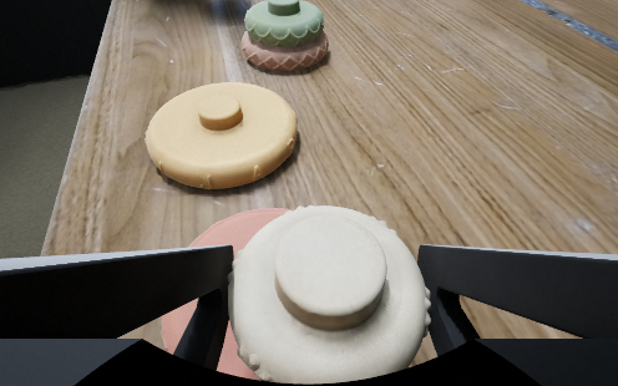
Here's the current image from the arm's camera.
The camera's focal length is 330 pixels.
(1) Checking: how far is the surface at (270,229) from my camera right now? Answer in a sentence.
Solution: The depth is 9.1 cm.
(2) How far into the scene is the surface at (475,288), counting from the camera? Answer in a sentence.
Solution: I'd estimate 6.4 cm.
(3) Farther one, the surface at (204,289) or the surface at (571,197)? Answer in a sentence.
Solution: The surface at (571,197) is farther.
